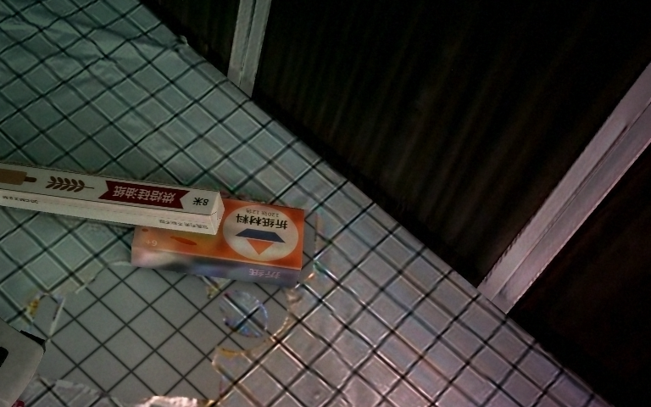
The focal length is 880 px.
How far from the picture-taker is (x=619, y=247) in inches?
45.89

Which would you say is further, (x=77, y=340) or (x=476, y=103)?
(x=476, y=103)

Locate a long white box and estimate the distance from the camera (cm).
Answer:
(77, 186), 107.5 cm

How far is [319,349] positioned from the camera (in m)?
1.095

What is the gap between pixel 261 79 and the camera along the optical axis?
4.760 feet

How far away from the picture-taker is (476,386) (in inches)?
43.70

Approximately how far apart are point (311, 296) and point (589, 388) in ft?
1.246

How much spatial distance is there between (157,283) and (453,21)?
495mm

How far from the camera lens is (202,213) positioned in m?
1.046

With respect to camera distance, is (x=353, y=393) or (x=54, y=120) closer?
(x=353, y=393)

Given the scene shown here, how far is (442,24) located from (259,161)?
12.47 inches

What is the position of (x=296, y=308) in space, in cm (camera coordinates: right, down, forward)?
(-3.7, 13.3, 112.1)

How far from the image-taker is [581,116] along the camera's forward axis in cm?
105.2

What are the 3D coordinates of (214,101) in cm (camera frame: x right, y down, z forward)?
(-16.1, -14.9, 128.0)

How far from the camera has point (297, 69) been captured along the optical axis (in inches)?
54.08

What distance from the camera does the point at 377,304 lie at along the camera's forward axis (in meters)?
1.147

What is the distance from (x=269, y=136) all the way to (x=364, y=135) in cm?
16.9

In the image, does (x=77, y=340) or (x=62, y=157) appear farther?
(x=62, y=157)
